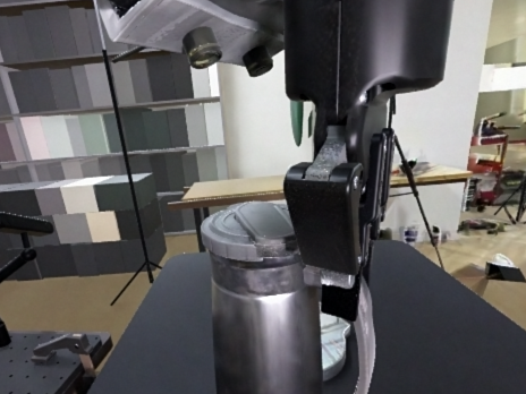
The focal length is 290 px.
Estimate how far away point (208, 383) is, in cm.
42.7
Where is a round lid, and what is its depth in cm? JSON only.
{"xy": [255, 227], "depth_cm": 18.6}
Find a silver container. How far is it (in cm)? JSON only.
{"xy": [257, 307], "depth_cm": 18.9}
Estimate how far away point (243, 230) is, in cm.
19.2
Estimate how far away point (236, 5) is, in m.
0.15
